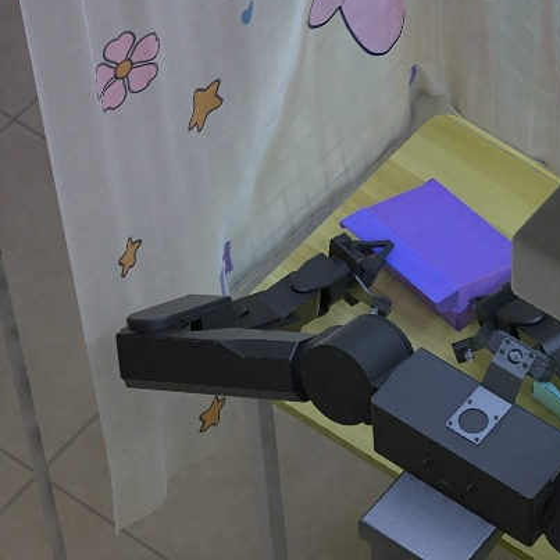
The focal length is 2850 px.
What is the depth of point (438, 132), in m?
4.644
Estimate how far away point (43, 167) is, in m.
5.567
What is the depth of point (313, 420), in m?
4.295
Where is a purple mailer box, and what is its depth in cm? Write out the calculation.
Pixel: (448, 260)
Opposite edges: (398, 281), (465, 204)
Apparent span = sqrt((465 - 398)^2 + (281 - 204)^2) = 102 px
Real span: about 16.4 cm
Depth = focal length * real span / apparent span = 2850 * 16.4 / 102 = 458.2 cm
